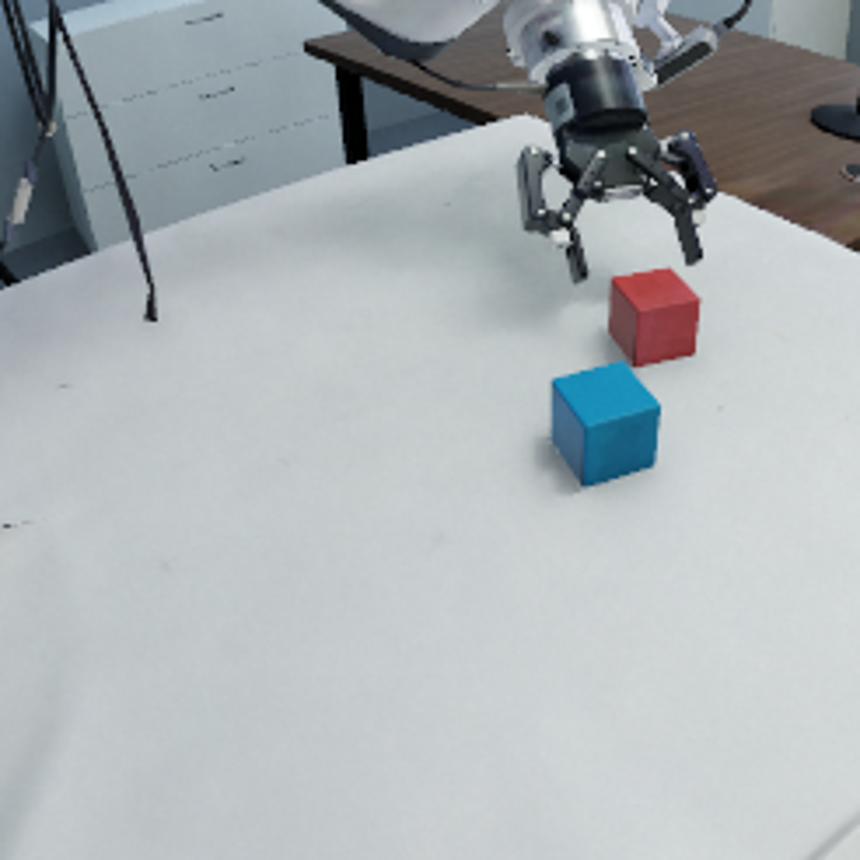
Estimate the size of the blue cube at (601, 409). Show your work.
Physical span ≈ 6.7 cm
Edge pixels: (590, 371), (621, 478)
Span in the image = √((621 − 590)² + (478 − 371)²) = 111 px
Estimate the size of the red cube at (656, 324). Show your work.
Physical span ≈ 6.9 cm
Edge pixels: (647, 269), (663, 363)
Span in the image = √((663 − 647)² + (363 − 269)²) = 95 px
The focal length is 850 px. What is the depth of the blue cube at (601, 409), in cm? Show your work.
Depth = focal length × physical span / span in the image = 850 × 6.7 / 111 = 51.3 cm
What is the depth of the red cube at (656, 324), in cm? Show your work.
Depth = focal length × physical span / span in the image = 850 × 6.9 / 95 = 61.7 cm
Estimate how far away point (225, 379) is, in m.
0.60
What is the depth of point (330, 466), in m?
0.52
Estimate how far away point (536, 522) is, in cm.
48.0
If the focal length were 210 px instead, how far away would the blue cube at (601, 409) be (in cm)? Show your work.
Depth = focal length × physical span / span in the image = 210 × 6.7 / 111 = 12.7 cm
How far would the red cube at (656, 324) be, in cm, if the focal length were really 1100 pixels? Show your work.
Depth = focal length × physical span / span in the image = 1100 × 6.9 / 95 = 79.9 cm
